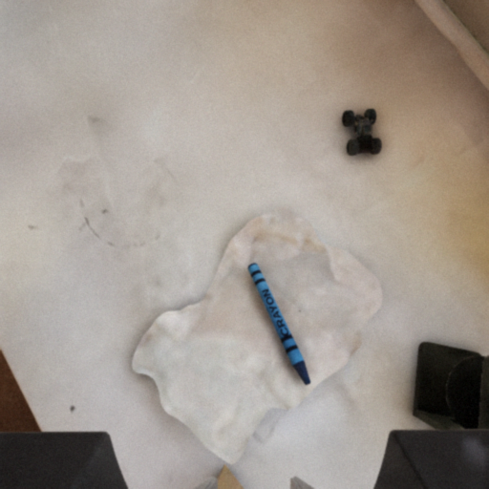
How should the TCP move, along its own three axes, to reach the blue crayon at (x=278, y=326) in centimetres?
Answer:
1.6 centimeters right, 2.5 centimeters up and 8.5 centimeters forward to get there.
Where's the small black toy at (x=368, y=117) relative to the claw, left or right?
Answer:
Right, I think.
Estimate how far the spot at pixel (x=342, y=430) sits to the left or right of the gripper tips. I need it in centimetres.
Answer:
That's 6.5 centimeters right.
Relative to my fingertips, how far to the side is the spot at pixel (x=72, y=201) in centimetres?
Answer:
Around 14.2 centimeters left.
State the lateral offset of the spot at pixel (x=96, y=412) with respect to the gripper tips. I need it in centimetres.
Answer:
Probably 10.9 centimeters left.
Distance from the jaw tips to the spot at pixel (x=96, y=412) along the approach axis in centimetres?
Answer:
9.1 centimeters forward.
